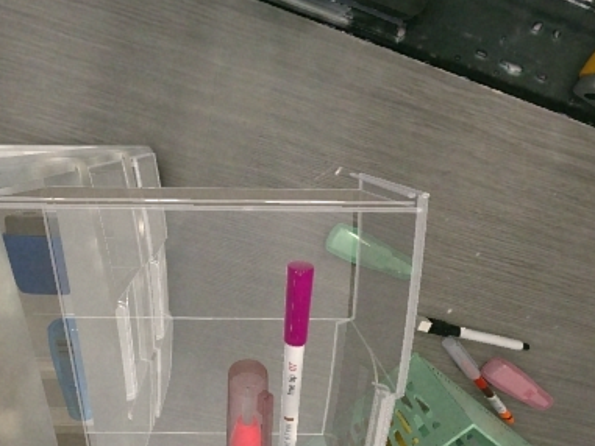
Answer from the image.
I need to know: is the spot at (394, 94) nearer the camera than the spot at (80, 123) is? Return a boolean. false
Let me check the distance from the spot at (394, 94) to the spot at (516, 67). They're about 3.6 inches apart.
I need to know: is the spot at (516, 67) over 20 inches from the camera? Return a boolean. false
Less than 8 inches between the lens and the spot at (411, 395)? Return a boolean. false
